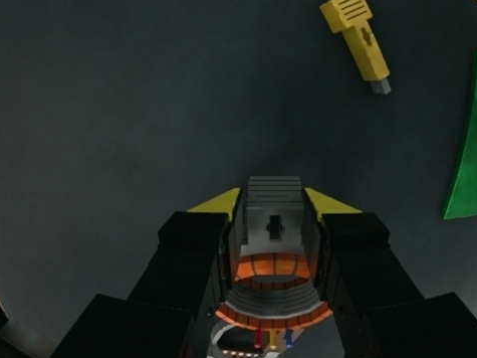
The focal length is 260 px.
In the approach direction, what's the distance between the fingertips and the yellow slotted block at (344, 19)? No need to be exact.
3 in
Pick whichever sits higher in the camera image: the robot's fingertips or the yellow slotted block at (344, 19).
the yellow slotted block at (344, 19)
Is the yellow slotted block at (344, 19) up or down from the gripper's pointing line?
up
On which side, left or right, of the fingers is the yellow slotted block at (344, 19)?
right
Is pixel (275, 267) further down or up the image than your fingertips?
down
